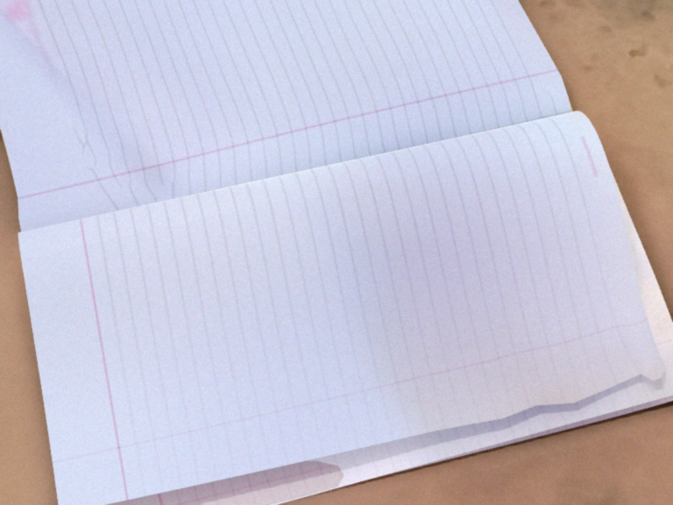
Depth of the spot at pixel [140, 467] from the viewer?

~994 mm

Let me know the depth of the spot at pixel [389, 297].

~1040 mm

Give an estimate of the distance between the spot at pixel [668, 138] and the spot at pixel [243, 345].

~265 mm

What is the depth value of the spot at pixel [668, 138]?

~1132 mm

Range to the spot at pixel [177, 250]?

~1043 mm

